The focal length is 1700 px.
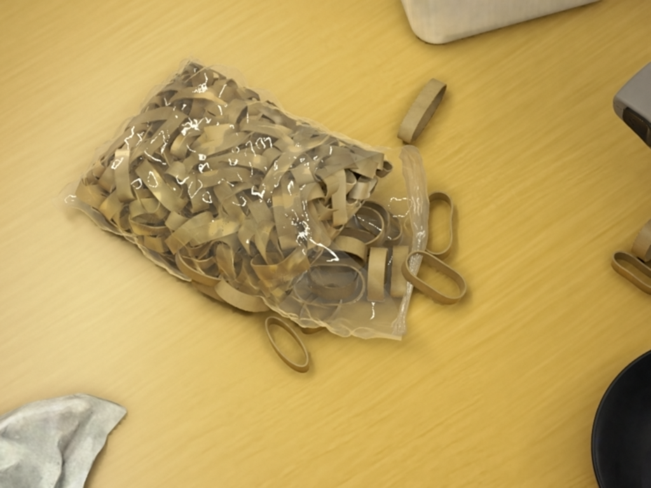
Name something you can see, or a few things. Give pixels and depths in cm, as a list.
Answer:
- rubber band (444,253): 129.7 cm
- brown band (636,282): 128.0 cm

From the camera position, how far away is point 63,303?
1310 mm

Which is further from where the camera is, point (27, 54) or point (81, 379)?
point (27, 54)

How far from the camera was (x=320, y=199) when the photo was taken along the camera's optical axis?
1.24 m

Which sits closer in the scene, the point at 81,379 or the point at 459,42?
the point at 81,379

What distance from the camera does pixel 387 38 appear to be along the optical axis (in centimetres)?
140.0

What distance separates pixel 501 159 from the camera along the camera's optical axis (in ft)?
4.41

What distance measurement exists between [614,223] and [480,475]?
0.23 metres

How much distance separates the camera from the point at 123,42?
1414 mm

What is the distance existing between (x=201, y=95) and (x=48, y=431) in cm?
27.8

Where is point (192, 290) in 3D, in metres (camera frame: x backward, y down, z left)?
(-1.308, 0.035, 0.102)

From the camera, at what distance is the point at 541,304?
128.5 cm

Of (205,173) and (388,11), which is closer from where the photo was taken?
(205,173)

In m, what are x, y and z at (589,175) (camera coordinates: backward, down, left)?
(-1.332, -0.053, -0.207)

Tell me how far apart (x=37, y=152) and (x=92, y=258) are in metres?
0.11

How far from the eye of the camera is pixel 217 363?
1.28 meters

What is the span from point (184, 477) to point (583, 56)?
18.51 inches

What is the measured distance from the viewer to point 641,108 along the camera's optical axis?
109.8 centimetres
